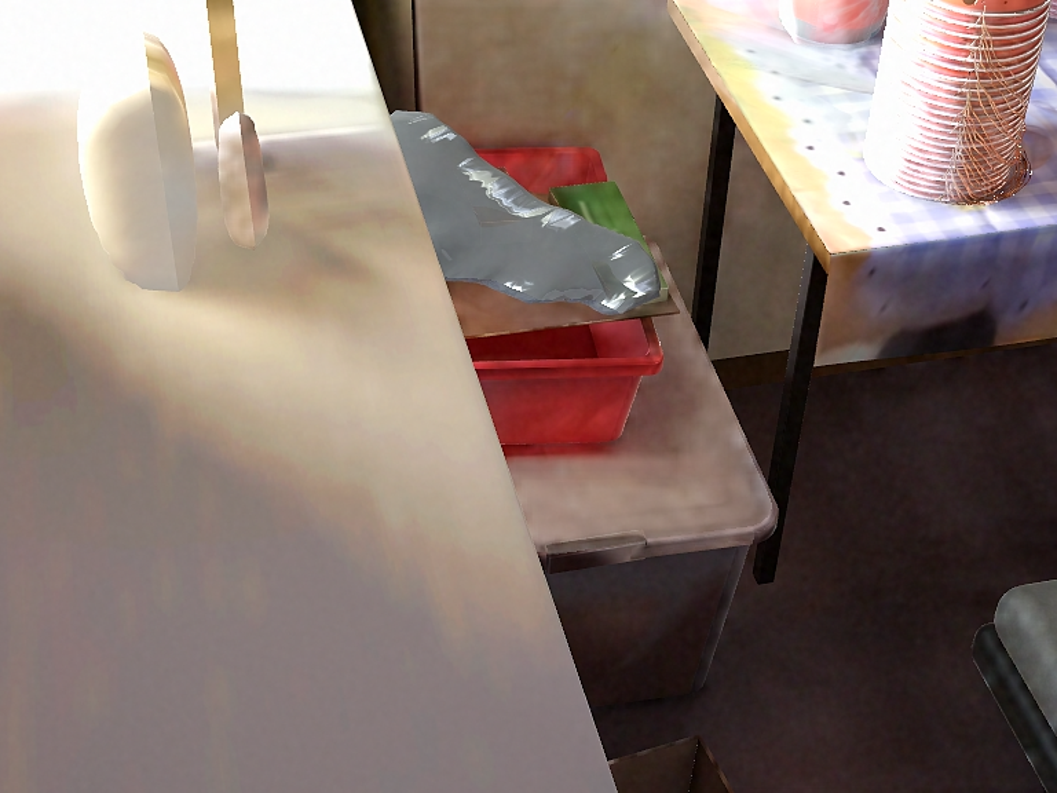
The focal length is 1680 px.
In this picture, how far from the camera is the off-white slab at <119, 174>?
A: 1.72 m
B: 1.21 m
C: 3.49 m
D: 2.45 m
Answer: B
Give me the width of the off-white slab at <119, 174>, please.
A: 0.08 m
B: 0.05 m
C: 0.15 m
D: 0.27 m
Answer: A
How much jaw opening does the small pinkish-grey slab at <242, 225> require?
A: 0.03 m
B: 0.02 m
Answer: A
What is the depth value of the small pinkish-grey slab at <242, 225>?
A: 1.25 m
B: 0.87 m
Answer: A
Along its longest axis, how long is the small pinkish-grey slab at <242, 225>?
A: 0.10 m
B: 0.17 m
Answer: A
Give me the direct distance from the off-white slab at <119, 174> to the small pinkish-grey slab at <242, 225>.
A: 0.10 m
B: 0.05 m
C: 0.07 m
D: 0.03 m
Answer: A
